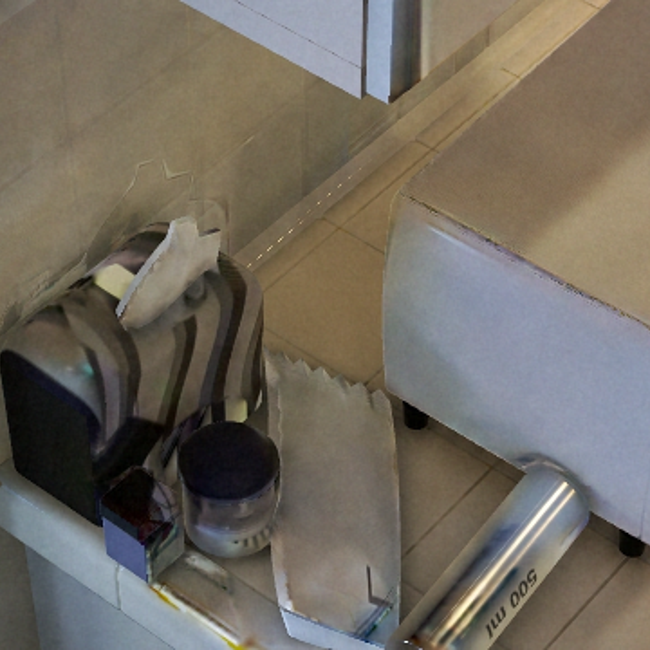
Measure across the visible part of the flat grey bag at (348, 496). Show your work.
Physical size ≈ 7.7 cm
Opposite edges: (280, 498), (398, 495)
Apparent size = √((398 − 280)² + (498 − 495)²) = 118 px
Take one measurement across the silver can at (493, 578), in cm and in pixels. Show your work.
Physical size ≈ 5.0 cm
Opposite edges: (460, 550), (523, 603)
Apparent size = √((523 − 460)² + (603 − 550)²) = 82 px
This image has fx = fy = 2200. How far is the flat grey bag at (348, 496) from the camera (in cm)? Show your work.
Distance from the camera = focal length × physical size / apparent size = 2200 × 7.7 / 118 = 143.6 cm
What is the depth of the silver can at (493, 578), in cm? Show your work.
Distance from the camera = focal length × physical size / apparent size = 2200 × 5.0 / 82 = 134.1 cm
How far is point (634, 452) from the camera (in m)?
1.33
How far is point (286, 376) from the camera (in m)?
1.47
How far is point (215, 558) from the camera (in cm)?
139.3
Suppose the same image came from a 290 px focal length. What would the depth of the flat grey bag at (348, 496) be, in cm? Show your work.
Distance from the camera = focal length × physical size / apparent size = 290 × 7.7 / 118 = 18.9 cm
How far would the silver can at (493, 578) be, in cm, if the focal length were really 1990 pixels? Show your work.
Distance from the camera = focal length × physical size / apparent size = 1990 × 5.0 / 82 = 121.3 cm
